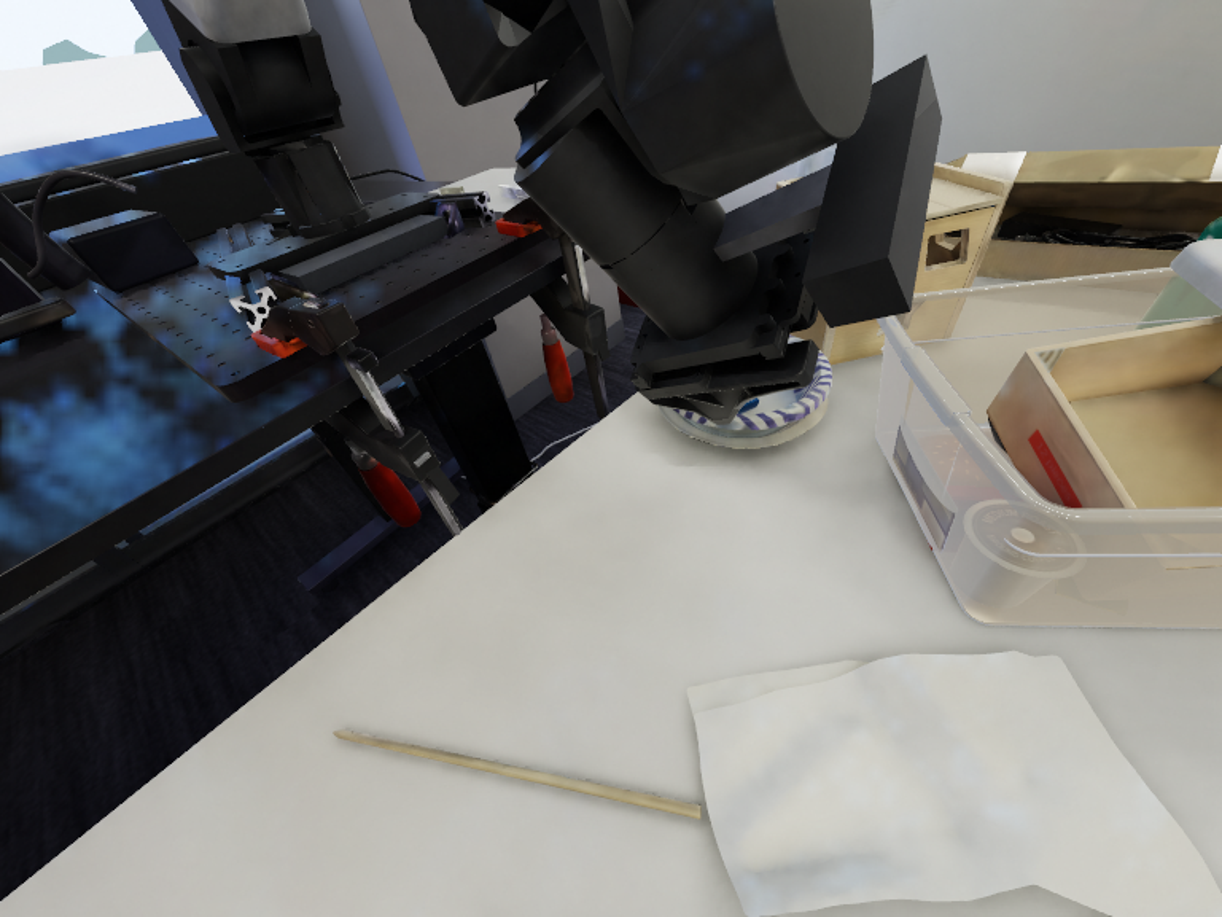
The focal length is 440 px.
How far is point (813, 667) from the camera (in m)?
0.244
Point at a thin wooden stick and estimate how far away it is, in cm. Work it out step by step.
Location: (428, 753)
Endpoints: (334, 731), (701, 812)
Size in the image = sqrt((701 - 334)**2 + (812 - 731)**2) = 376 px
Physical size ~ 20.9 cm
Depth = focal length * physical size / size in the image = 440 * 20.9 / 376 = 24.5 cm
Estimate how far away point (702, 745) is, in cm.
22.4
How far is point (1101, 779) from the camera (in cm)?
18.0
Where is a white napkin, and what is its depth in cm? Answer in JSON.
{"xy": [920, 780], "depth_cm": 19.9}
